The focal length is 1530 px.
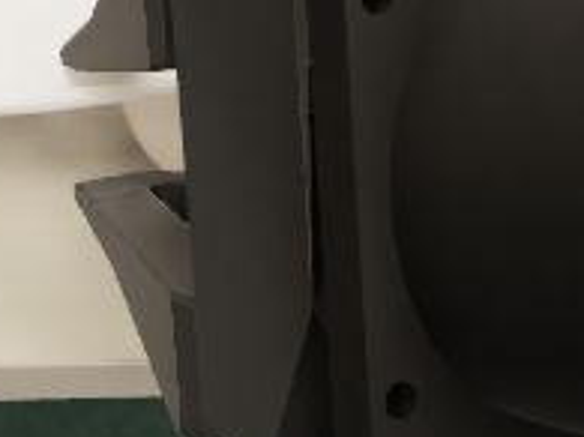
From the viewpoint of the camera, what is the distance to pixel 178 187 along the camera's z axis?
0.239m

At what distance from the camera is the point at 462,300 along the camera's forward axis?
0.148 meters

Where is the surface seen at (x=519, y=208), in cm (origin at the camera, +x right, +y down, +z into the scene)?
(2.0, -0.1, 13.9)

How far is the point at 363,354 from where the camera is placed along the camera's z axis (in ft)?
0.500

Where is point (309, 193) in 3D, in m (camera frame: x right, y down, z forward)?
(0.002, -0.003, 0.153)

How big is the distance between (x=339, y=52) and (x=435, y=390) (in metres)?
0.036

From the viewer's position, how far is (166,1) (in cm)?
16.8

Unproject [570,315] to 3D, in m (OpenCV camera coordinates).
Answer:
(0.024, 0.008, 0.138)

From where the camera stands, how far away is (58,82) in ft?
0.774

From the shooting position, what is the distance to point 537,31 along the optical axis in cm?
14.0

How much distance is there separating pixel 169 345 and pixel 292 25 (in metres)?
0.046

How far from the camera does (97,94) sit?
0.748ft

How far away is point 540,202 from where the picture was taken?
5.38 inches

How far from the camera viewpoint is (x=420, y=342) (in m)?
0.156
